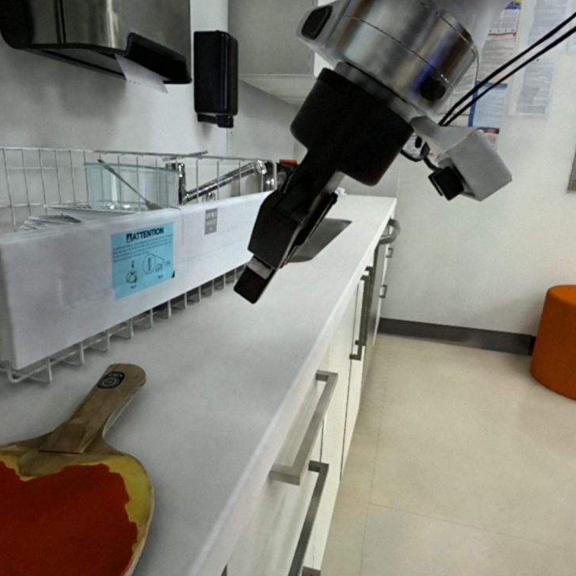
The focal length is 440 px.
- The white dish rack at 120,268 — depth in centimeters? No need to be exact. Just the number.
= 42
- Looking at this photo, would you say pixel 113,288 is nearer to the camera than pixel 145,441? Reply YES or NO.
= NO
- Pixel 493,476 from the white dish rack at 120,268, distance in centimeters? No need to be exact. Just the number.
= 162
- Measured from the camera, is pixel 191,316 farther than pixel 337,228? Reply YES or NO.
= NO
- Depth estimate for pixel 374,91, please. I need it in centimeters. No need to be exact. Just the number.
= 27
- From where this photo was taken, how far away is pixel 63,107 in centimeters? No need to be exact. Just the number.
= 93
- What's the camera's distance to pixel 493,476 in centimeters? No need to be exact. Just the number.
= 158
